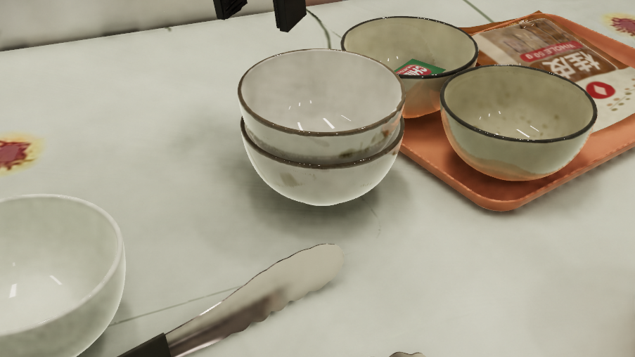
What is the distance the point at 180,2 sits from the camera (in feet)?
2.641

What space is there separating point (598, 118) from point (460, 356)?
0.978 ft

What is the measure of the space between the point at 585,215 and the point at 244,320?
0.850 feet

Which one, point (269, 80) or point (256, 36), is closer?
point (269, 80)

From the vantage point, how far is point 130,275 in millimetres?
506

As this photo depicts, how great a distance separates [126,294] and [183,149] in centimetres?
16.4

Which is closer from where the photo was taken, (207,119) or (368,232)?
(368,232)

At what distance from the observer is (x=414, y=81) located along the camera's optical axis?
60.0 cm

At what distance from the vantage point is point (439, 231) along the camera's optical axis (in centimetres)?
54.2

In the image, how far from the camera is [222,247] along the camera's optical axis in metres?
0.528

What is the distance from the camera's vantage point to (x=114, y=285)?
1.392 feet

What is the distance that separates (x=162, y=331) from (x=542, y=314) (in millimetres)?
229

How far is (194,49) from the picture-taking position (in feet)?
2.522

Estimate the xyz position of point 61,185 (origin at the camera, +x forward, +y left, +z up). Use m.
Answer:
(0.584, 0.189, -0.005)

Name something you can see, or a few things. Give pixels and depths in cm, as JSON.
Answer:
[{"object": "grey green bowl", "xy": [527, 142], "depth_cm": 52.6}, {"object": "brown-rimmed white bowl", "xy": [276, 173], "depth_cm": 52.0}]

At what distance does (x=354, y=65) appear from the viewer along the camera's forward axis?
57.8 centimetres

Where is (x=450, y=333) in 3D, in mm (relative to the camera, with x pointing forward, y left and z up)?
(465, -79, -92)

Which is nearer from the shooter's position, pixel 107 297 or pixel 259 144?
pixel 107 297
